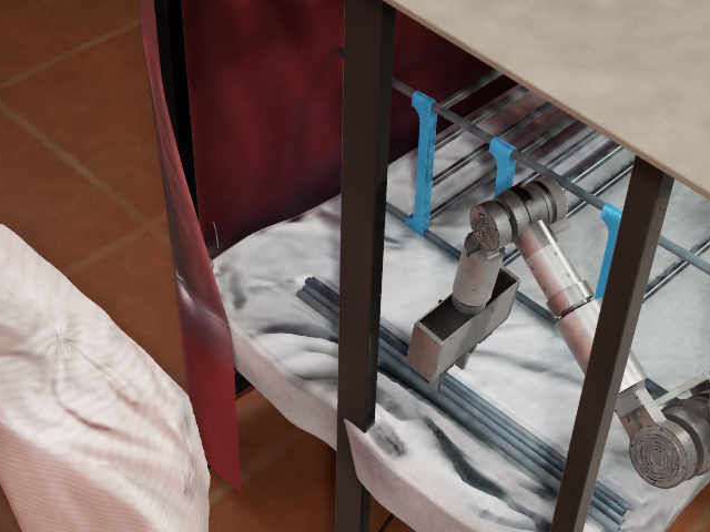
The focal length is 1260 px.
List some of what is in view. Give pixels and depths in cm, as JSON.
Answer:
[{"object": "rod", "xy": [464, 387], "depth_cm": 170.8}]

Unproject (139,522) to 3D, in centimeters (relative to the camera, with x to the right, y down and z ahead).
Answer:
(-28.9, 34.5, 169.9)

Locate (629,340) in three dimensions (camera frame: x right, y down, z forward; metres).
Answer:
(0.260, 0.071, 1.192)

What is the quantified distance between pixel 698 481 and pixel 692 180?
0.867m

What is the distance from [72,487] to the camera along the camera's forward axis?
66.87 inches

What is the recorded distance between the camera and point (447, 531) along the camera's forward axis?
161.0 centimetres

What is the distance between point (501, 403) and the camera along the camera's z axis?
1707 millimetres

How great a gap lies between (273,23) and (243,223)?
13.60 inches

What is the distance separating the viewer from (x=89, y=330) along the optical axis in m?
1.774

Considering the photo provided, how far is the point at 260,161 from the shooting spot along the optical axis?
190.0 cm

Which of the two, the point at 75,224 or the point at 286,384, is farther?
the point at 75,224

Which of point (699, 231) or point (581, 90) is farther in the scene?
point (699, 231)

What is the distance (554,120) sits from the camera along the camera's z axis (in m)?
2.157

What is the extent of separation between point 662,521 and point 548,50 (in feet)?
2.677

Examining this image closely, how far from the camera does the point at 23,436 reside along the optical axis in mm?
1643

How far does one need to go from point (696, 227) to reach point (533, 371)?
41.6 cm

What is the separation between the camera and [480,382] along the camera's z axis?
173.4 centimetres

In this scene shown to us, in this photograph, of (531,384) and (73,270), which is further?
(73,270)
